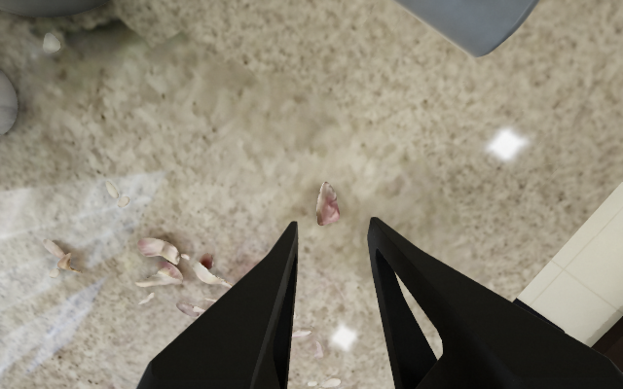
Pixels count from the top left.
> Checking: how far is the curled garlic peel at [173, 273] from my camera right now?
[A] 147 mm
[B] 328 mm
[C] 220 mm
[D] 490 mm
[A] 147 mm
> What distance is there between the spot at [526, 137] and the curled garlic peel at [173, 273]?
[A] 66 mm
[B] 235 mm
[C] 35 mm
[D] 125 mm
[B] 235 mm
> depth of the spot at [526, 137]
[A] 138 mm
[B] 74 mm
[C] 260 mm
[D] 488 mm
[A] 138 mm
> How far is the spot at [381, 245] away from the pale garlic peel at [201, 274]?
[A] 52 mm
[B] 227 mm
[C] 25 mm
[D] 109 mm
[D] 109 mm
> From the camera's point of view, which is nearer: the spot at [381, 245] or the pale garlic peel at [201, 274]?
[A] the spot at [381, 245]
[B] the pale garlic peel at [201, 274]
[A] the spot at [381, 245]
> How much distance separates the camera from the spot at [206, 229]?
[A] 147 mm
[B] 75 mm
[A] 147 mm
